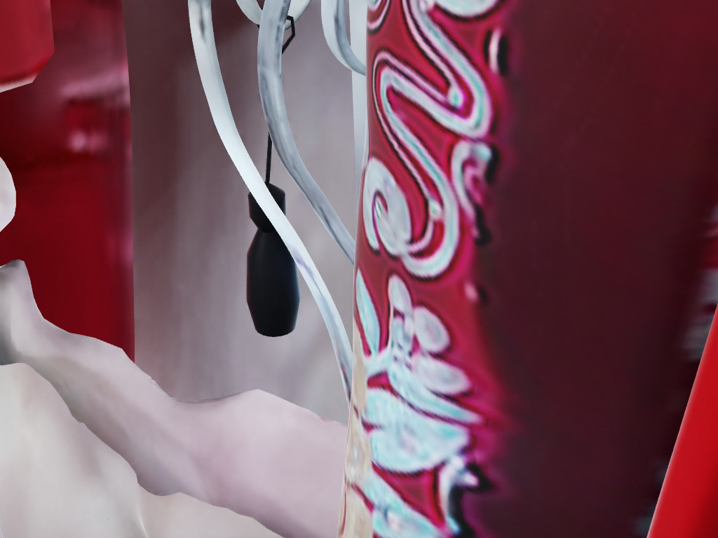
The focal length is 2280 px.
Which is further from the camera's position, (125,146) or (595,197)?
(125,146)

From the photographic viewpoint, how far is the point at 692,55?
35.5 centimetres

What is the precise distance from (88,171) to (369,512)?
0.820 meters

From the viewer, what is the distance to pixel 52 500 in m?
0.791

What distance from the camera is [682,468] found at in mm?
380

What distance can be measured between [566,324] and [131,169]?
87.1 centimetres

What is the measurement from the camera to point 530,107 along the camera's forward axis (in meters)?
0.368

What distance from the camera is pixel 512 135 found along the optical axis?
37.2cm

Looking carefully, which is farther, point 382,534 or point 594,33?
point 382,534

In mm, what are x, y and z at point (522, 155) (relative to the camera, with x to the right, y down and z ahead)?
(27, -19, 372)

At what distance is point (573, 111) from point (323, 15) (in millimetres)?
395

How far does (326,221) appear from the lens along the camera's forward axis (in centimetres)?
79.1

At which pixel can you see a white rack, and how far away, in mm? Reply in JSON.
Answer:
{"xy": [242, 159], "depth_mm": 805}

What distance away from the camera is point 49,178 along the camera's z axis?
1219 millimetres

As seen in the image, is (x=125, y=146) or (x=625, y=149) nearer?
(x=625, y=149)

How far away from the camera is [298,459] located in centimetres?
72.3

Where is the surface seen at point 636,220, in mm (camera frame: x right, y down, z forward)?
(45, -8, 370)

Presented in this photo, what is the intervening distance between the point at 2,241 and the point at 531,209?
35.01 inches
